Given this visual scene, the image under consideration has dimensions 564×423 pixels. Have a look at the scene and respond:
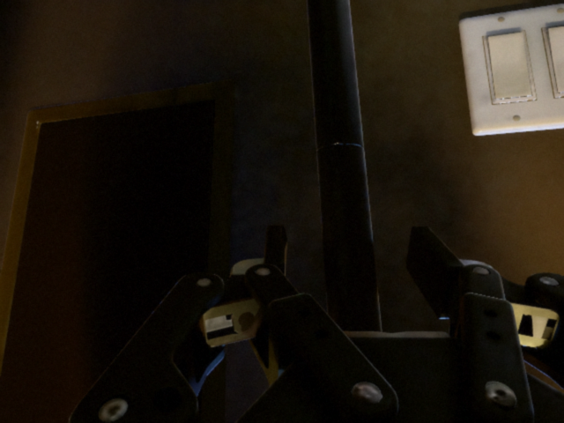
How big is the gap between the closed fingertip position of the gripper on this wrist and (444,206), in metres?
0.182

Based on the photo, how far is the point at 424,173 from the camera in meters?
0.330

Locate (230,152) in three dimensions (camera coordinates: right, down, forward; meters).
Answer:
(-0.051, -0.058, 0.378)

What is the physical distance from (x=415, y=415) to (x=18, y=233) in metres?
0.458

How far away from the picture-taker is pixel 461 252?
0.309m

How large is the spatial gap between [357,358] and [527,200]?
0.290 metres

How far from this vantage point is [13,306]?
0.395 metres

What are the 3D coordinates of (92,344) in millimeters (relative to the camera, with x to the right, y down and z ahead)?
(-180, 126, 365)

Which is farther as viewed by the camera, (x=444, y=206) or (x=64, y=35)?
(x=64, y=35)

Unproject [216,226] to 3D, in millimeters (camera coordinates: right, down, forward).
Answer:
(-62, 14, 363)

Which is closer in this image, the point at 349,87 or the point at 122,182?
the point at 349,87

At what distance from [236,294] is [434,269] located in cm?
7.4

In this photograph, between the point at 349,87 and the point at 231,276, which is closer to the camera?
the point at 231,276

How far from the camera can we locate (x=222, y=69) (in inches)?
15.88

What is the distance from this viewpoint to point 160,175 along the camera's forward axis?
0.389m

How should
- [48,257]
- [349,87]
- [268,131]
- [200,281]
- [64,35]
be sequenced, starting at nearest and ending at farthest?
1. [200,281]
2. [349,87]
3. [268,131]
4. [48,257]
5. [64,35]

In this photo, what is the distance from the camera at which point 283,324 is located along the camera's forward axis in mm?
94

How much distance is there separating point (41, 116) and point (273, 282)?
447mm

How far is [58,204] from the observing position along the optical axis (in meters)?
0.411

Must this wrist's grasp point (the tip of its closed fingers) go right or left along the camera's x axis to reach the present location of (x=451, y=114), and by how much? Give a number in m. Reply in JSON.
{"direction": "right", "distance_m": 0.119}

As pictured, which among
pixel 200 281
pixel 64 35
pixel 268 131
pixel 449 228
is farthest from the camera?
pixel 64 35

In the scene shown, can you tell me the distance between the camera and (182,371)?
0.101 meters

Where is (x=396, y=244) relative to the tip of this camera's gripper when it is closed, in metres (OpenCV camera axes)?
(0.067, 0.014, 0.149)

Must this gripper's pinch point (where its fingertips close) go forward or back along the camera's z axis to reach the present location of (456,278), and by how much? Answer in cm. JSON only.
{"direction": "back", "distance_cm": 4.3}

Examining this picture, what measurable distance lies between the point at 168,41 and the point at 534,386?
0.451m

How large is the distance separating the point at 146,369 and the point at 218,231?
0.920 feet

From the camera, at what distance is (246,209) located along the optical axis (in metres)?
0.361
